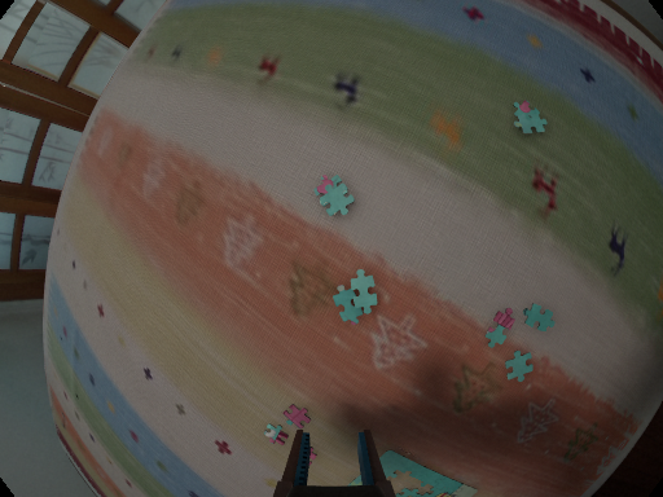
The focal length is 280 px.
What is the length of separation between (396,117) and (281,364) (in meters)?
0.204

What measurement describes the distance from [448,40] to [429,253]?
0.179m

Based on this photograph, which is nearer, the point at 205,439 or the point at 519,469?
the point at 519,469

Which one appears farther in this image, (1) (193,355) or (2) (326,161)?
(1) (193,355)

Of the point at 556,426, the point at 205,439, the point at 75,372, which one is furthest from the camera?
the point at 75,372

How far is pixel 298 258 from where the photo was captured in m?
0.198

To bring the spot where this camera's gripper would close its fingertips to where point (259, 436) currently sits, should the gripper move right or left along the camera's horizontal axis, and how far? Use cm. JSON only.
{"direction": "left", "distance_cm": 6.6}

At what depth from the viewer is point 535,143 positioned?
0.504 ft

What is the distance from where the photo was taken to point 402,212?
179 millimetres

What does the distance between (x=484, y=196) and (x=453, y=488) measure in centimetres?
23.8

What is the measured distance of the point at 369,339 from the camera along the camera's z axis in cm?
18.2

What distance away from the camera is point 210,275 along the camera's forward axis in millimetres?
218

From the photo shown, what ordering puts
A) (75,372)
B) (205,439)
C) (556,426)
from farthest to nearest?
(75,372), (205,439), (556,426)

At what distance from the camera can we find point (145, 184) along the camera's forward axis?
0.248 m

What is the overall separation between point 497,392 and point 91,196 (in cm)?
51.2

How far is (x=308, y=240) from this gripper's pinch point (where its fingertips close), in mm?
134

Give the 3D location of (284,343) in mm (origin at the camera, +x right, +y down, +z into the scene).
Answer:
(-36, 72, 199)

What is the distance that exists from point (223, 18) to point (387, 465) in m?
0.488

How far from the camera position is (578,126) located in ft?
0.466

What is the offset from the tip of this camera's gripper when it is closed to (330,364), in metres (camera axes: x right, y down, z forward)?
(-0.002, -0.027, 0.058)

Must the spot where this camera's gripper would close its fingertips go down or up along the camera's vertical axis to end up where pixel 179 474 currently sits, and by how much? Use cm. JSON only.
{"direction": "down", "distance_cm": 18.2}

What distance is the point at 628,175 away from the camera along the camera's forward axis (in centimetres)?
12.7

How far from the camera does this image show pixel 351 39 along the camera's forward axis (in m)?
0.192

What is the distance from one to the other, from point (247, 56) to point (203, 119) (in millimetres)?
78

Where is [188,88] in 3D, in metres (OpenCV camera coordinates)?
(-0.155, -0.174, 0.239)

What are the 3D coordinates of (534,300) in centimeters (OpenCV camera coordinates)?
(13.9, 3.6, 15.3)
